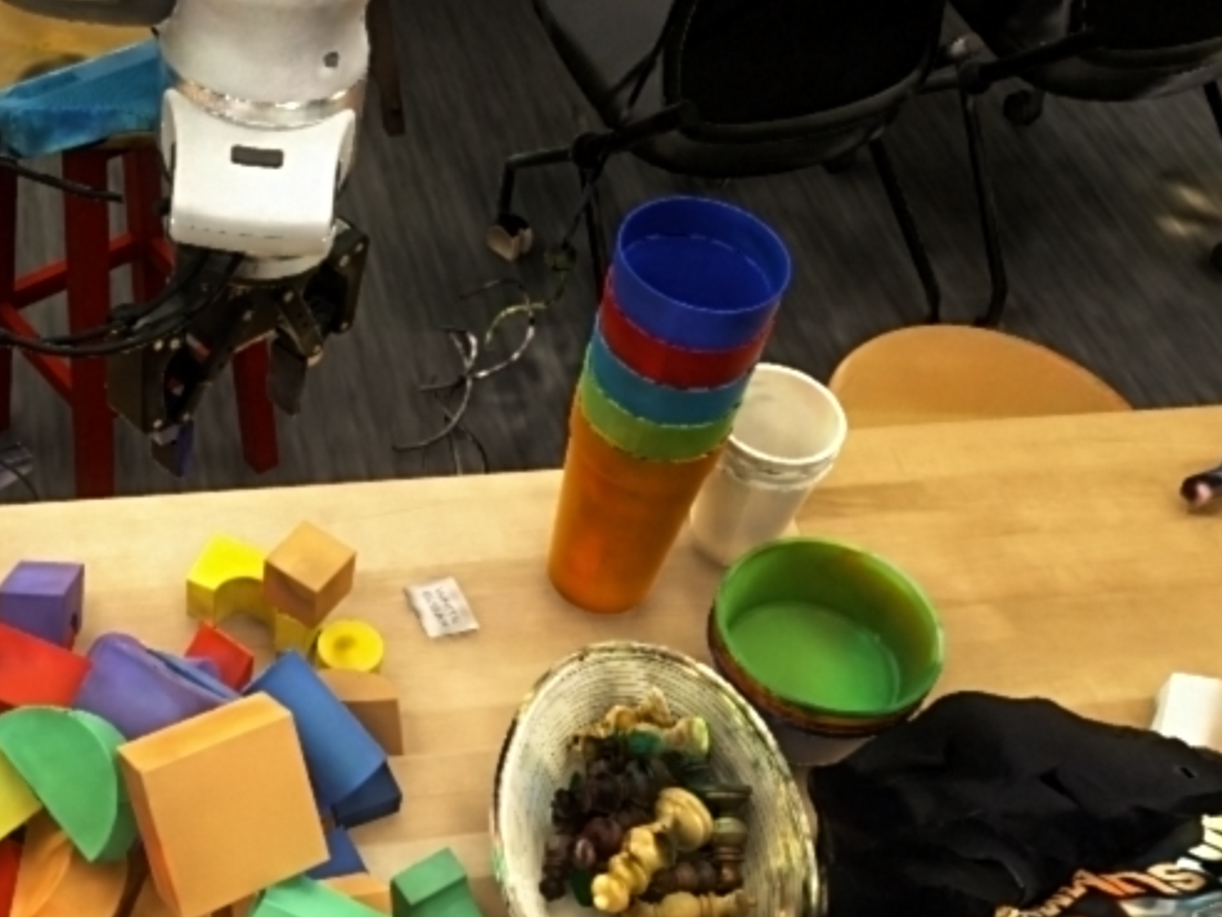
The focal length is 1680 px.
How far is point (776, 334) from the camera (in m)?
2.67
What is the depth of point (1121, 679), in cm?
102.6
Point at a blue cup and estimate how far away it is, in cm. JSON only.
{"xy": [699, 269], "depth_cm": 90.6}
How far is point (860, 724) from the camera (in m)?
0.90
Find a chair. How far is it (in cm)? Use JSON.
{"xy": [776, 8], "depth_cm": 209.8}
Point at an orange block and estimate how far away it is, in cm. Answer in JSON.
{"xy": [314, 592], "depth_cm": 91.2}
